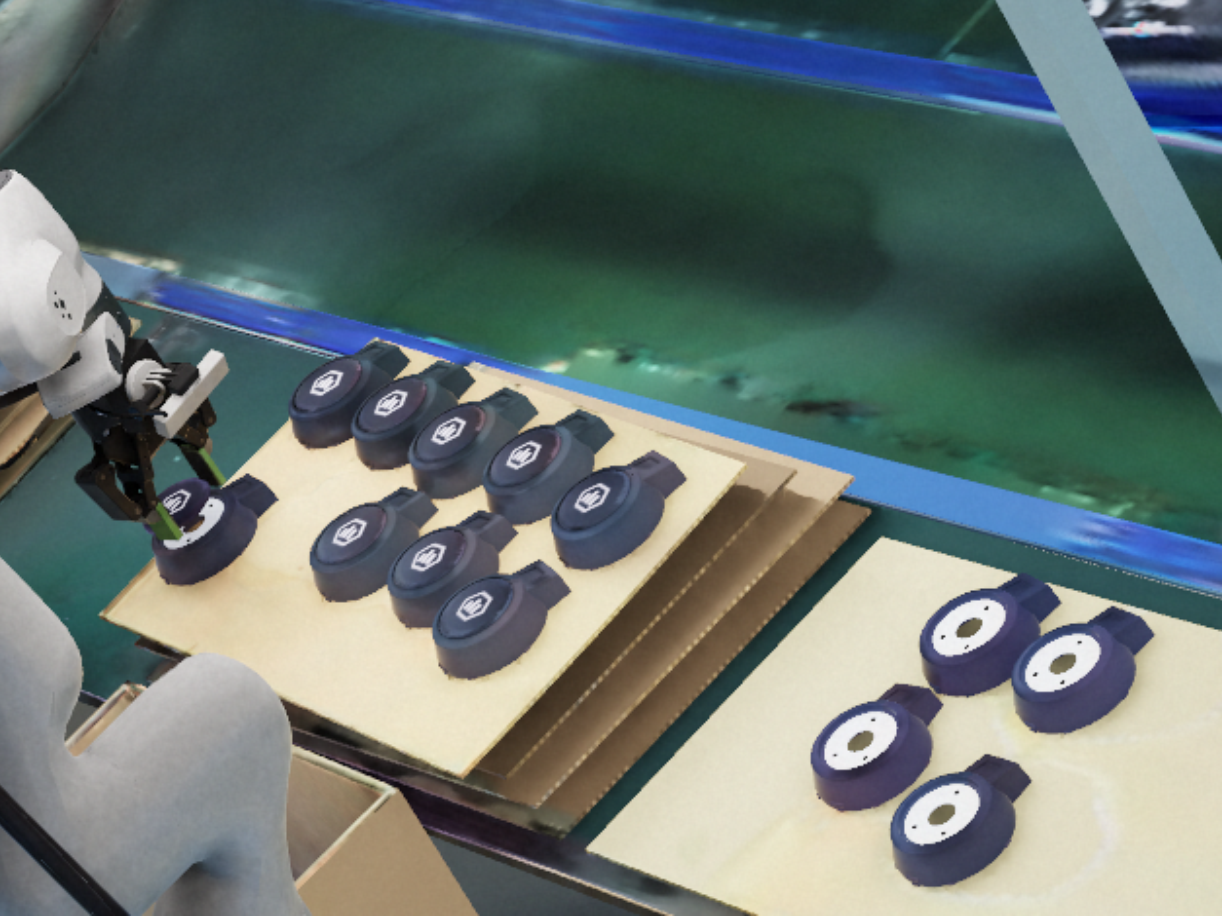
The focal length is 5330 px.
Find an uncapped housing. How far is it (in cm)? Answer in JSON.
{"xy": [837, 766], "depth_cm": 391.5}
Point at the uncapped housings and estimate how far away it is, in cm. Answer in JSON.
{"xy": [913, 842], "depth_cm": 380.5}
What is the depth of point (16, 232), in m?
4.168
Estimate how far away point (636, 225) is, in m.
4.695
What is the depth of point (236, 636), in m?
4.294
